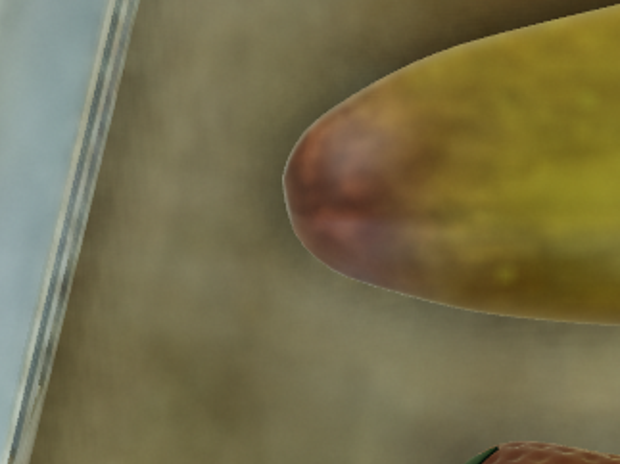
Query: What's the camera depth reading for the spot at [85, 286]?
Result: 18.9 cm
Query: Tell me how far into the scene the yellow banana at pixel [465, 202] sits, measured from the camera.
Result: 15.6 cm
Query: depth from camera for the spot at [382, 39]
Result: 18.3 cm
Query: Can you tell how far the spot at [607, 23] is from the camera?
Result: 16.0 cm
Query: Estimate the real-world distance between the yellow banana at pixel [465, 202] and the spot at [382, 39].
Result: 3.4 cm
Query: Tell me how far into the scene the spot at [321, 407] sits, measured from the camera.
Result: 19.4 cm
Query: Let me check the distance from the spot at [336, 463] to the spot at [551, 422].
Result: 2.5 cm
